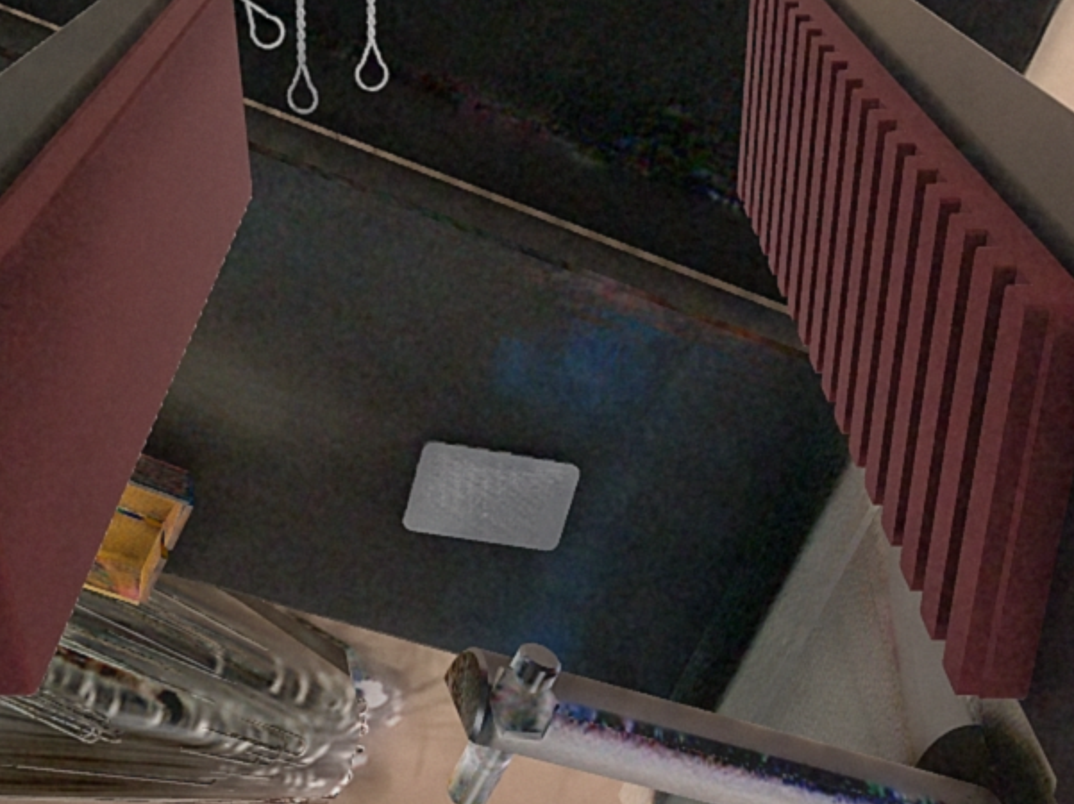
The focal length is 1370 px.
| the flat grey metal plate length | 0.038 m |
| the flat grey metal plate distance to camera | 0.318 m |
